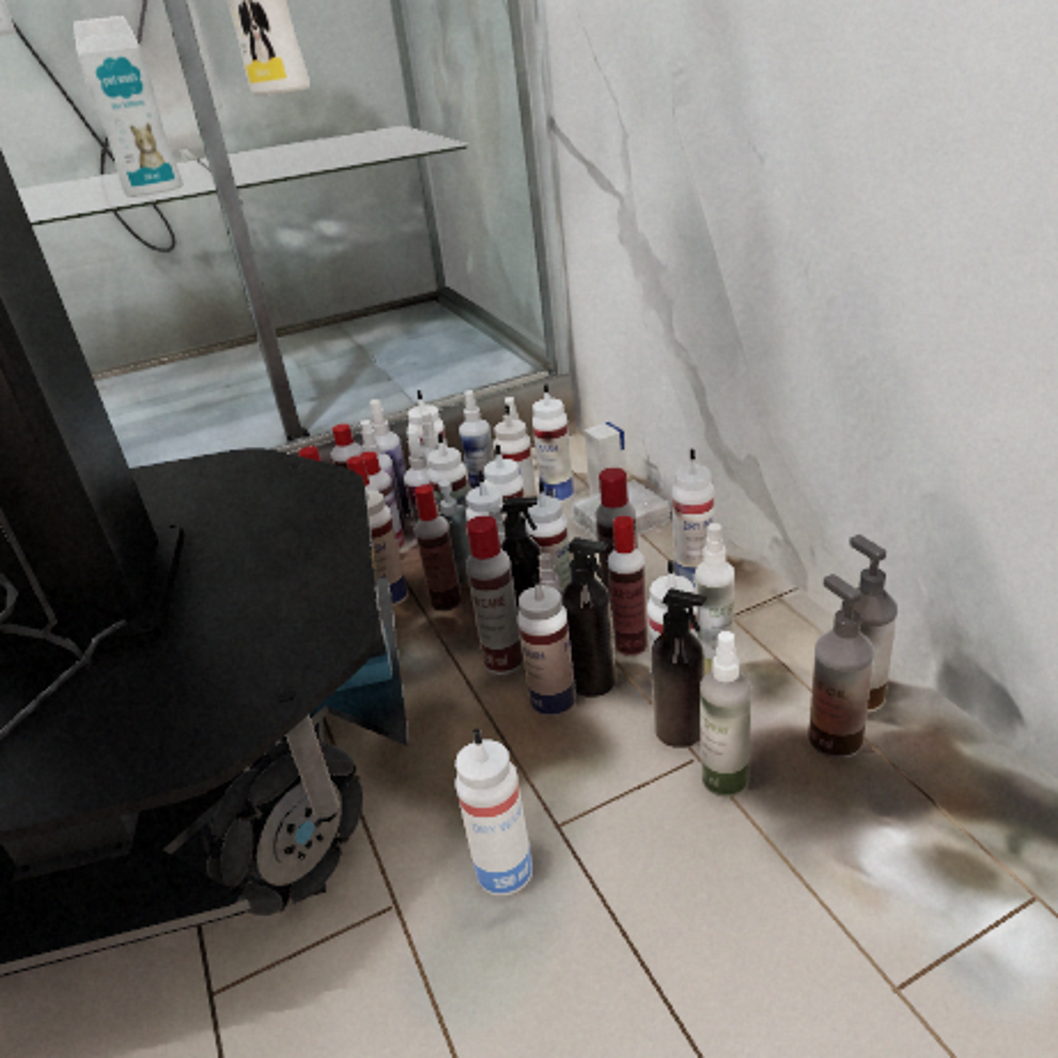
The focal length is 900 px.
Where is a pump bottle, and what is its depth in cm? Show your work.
Position in the image: (843, 726)
Opposite edges: (814, 664), (872, 670)
Size in pixels = sqrt((872 - 814)^2 + (670 - 664)^2) = 58 px
Real size ≈ 5.1 cm
Distance from the camera = focal length * real size / size in pixels = 900 * 5.1 / 58 = 79.1 cm
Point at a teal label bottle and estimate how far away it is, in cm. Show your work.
Position in the image: (138, 143)
Opposite edges: (98, 114), (155, 95)
Size in pixels = sqrt((155 - 98)^2 + (114 - 95)^2) = 60 px
Real size ≈ 7.2 cm
Distance from the camera = focal length * real size / size in pixels = 900 * 7.2 / 60 = 108.0 cm
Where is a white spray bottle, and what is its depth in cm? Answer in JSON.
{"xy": [733, 769], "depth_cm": 84.4}
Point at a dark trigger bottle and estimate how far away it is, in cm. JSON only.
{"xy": [678, 710], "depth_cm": 89.3}
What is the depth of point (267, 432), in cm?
138.6
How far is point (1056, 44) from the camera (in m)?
0.628
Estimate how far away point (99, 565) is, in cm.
69.1
